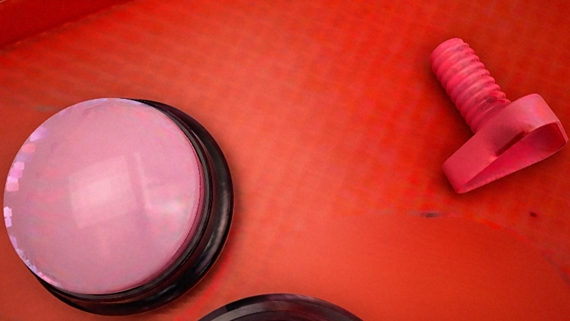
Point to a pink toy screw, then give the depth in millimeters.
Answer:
(479, 99), 192 millimeters

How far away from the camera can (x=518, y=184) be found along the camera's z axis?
0.205 meters

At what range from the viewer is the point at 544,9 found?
223 millimetres

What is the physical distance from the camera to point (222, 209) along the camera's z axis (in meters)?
0.195

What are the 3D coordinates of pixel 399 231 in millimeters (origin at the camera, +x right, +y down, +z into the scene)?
(47, 29, 202)

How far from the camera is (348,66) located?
220mm

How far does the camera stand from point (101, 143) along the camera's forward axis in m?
0.173

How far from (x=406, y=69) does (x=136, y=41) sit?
0.122 m

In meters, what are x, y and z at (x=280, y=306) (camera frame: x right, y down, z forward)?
(-0.001, 0.044, 0.150)

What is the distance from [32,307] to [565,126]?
23.3 cm

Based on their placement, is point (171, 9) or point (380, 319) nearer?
point (380, 319)

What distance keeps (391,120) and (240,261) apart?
3.44 inches

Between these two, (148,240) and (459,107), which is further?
(459,107)

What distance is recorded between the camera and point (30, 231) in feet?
0.556

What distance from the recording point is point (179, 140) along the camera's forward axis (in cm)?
17.9

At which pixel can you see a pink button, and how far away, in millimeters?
(134, 228), 167 millimeters

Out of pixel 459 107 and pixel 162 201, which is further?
pixel 459 107

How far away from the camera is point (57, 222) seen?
6.58 inches

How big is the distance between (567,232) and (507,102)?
0.060 meters
